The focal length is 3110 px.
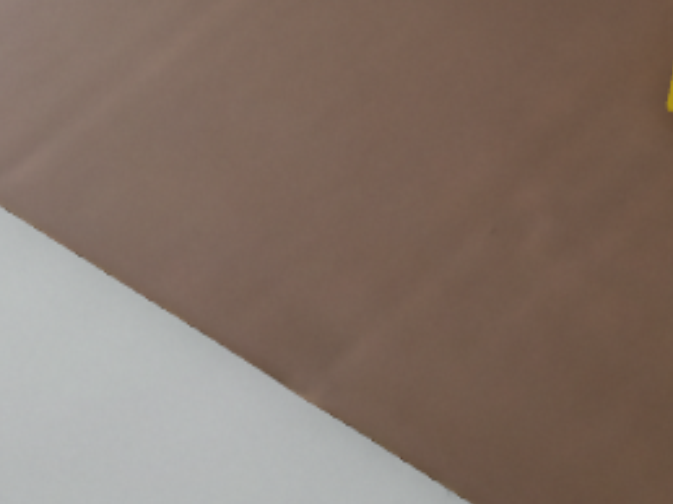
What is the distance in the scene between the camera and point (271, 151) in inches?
91.27

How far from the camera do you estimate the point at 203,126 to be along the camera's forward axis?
7.712 ft

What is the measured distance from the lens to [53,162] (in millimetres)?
2351

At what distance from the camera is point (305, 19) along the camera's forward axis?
7.927 ft

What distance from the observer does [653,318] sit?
213.8cm

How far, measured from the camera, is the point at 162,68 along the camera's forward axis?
2404 millimetres

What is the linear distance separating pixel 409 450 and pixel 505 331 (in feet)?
0.40

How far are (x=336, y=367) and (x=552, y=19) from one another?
1.219 ft

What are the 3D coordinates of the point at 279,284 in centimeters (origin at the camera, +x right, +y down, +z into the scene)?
(-4.1, 2.3, 222.1)

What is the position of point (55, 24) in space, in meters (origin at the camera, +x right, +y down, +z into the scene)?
(-0.222, -0.180, 2.462)

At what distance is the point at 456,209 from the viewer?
2.24 meters

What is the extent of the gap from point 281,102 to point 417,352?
0.29m

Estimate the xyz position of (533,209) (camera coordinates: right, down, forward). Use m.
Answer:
(0.142, -0.031, 2.231)

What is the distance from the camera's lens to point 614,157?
2253 millimetres

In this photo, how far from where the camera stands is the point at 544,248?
7.224 feet

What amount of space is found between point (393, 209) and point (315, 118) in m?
0.12
